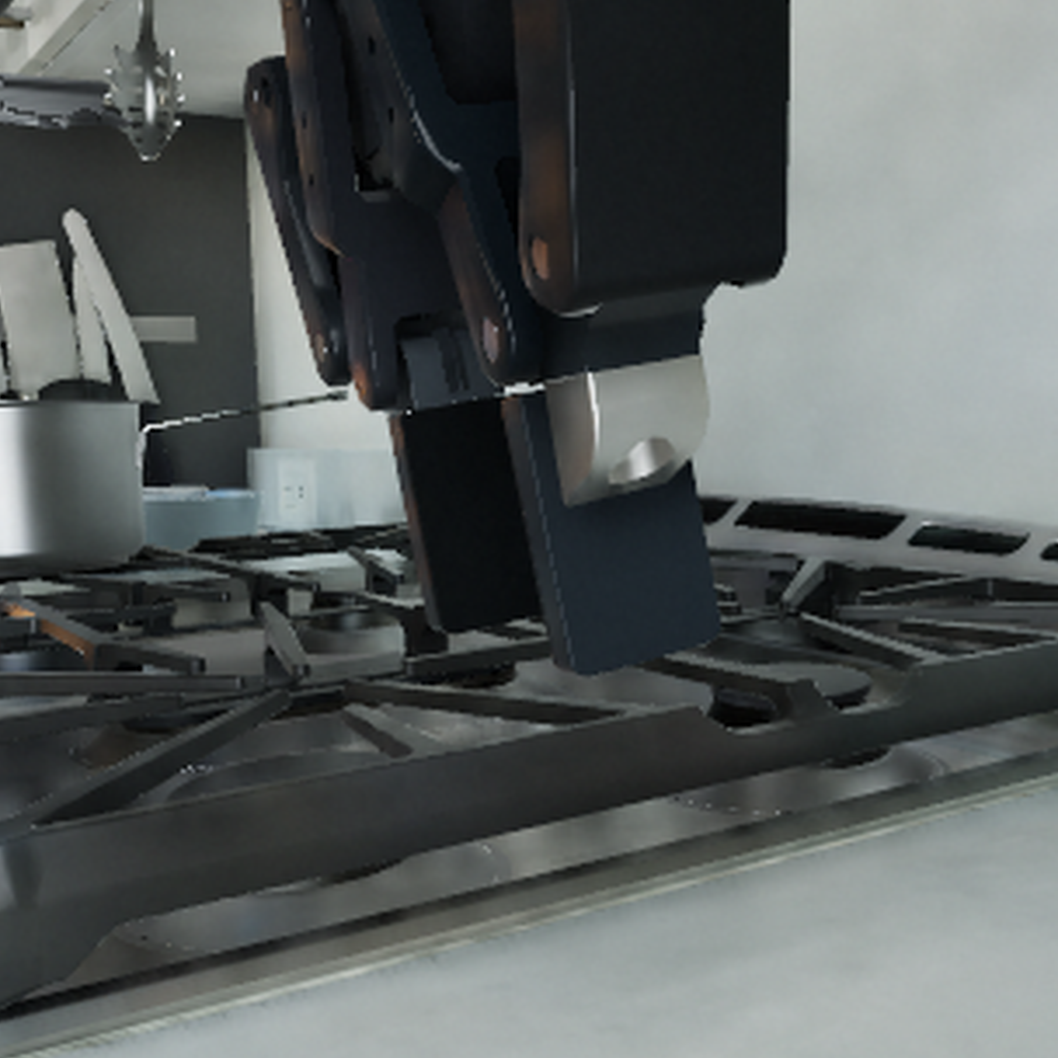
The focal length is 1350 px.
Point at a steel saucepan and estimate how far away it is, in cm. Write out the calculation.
Pixel: (64, 482)
Edge pixels: (106, 400), (110, 566)
Apparent span = √((110 − 106)² + (566 − 400)²) = 166 px
Real span ≈ 10.5 cm
Distance from the camera = focal length × real span / apparent span = 1350 × 10.5 / 166 = 85.4 cm
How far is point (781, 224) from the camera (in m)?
0.146
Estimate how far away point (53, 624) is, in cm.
63.1
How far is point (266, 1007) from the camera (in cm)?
31.0
